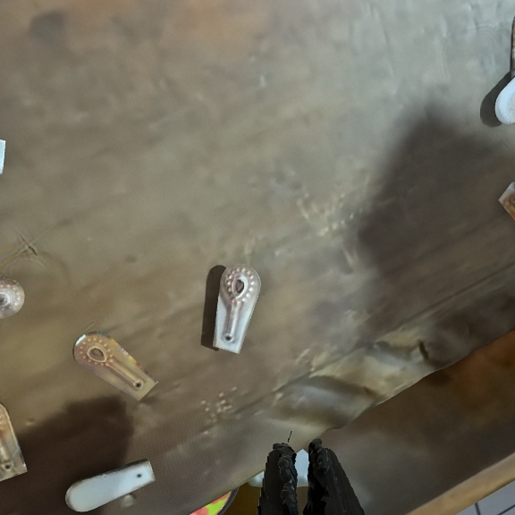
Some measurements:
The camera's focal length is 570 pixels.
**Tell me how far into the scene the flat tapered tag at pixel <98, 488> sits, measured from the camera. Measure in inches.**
Roughly 7.1 inches.

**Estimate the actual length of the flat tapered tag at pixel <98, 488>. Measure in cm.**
Roughly 2.8 centimeters.

